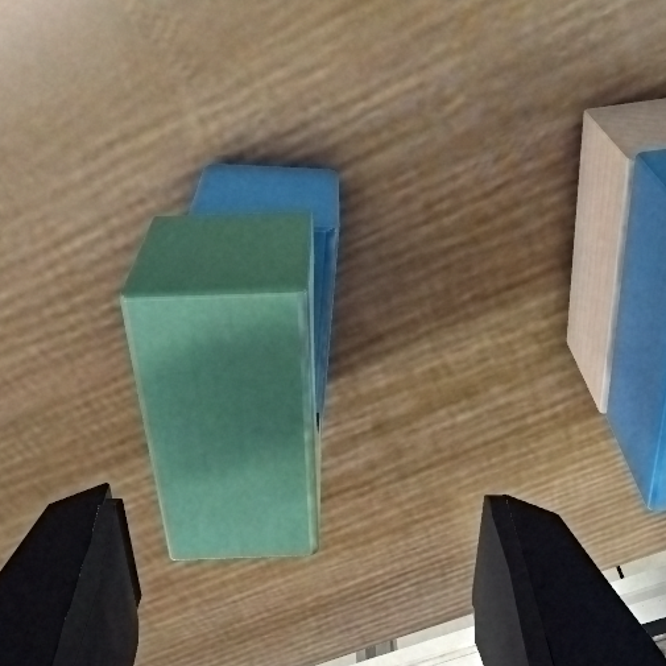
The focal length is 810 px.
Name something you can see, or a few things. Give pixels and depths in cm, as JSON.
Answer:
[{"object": "green block", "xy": [251, 314], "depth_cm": 12.8}]

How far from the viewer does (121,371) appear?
208mm

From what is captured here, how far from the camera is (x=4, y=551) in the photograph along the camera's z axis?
24.4 cm

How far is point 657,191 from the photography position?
137mm

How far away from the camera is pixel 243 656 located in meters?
0.274

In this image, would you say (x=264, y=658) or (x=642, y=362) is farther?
(x=264, y=658)

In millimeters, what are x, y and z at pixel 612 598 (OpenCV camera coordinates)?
(35, 33, 101)

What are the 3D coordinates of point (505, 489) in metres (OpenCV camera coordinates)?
(0.050, 0.045, 0.234)

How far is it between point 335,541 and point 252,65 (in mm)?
142

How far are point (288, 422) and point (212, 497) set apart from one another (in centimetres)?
2.3

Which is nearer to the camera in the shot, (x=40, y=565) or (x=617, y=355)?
(x=40, y=565)

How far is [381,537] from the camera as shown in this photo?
24.4 cm

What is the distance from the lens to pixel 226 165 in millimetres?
176

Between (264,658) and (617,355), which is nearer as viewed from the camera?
(617,355)

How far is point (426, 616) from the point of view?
10.42 inches

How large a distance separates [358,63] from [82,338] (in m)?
0.095

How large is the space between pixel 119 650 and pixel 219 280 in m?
0.057

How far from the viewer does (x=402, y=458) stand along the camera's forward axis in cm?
22.7
